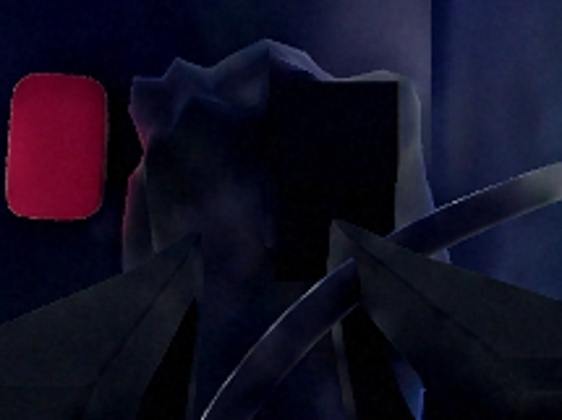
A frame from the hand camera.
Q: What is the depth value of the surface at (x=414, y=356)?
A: 6.9 cm
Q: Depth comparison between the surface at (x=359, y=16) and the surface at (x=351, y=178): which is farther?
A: the surface at (x=359, y=16)
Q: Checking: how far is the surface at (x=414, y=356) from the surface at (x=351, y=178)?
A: 7.4 cm
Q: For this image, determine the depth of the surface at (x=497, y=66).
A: 17.5 cm
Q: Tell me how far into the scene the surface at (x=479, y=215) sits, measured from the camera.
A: 10.0 cm
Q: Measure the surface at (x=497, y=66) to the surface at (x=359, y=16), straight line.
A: 7.0 cm
